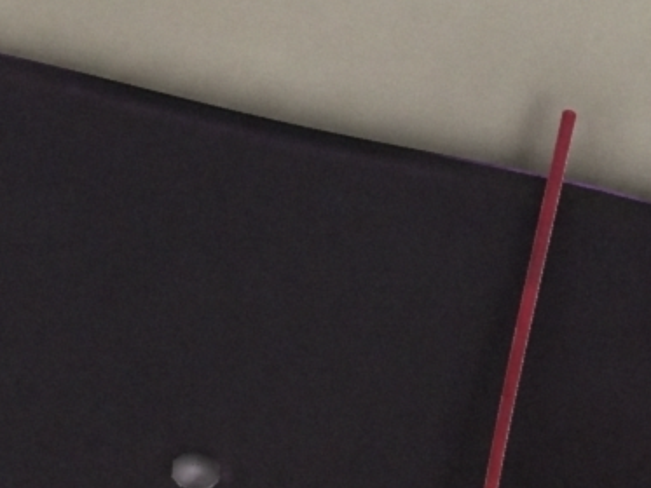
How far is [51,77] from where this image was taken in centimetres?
15.5

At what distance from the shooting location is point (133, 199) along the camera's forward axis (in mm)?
163

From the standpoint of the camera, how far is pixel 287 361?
0.173 meters

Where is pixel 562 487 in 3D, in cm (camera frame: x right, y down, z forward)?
(2.2, 2.3, 18.0)

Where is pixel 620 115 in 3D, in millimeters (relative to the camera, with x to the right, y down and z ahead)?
(24, -11, 156)

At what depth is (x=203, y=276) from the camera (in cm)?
16.7

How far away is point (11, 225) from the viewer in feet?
0.541

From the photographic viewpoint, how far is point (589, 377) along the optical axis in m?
0.171

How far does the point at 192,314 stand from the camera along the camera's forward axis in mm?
170

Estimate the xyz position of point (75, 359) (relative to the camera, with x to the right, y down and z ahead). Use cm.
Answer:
(-2.2, 1.0, 17.4)

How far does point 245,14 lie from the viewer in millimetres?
153

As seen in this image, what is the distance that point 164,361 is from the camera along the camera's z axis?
17.4cm
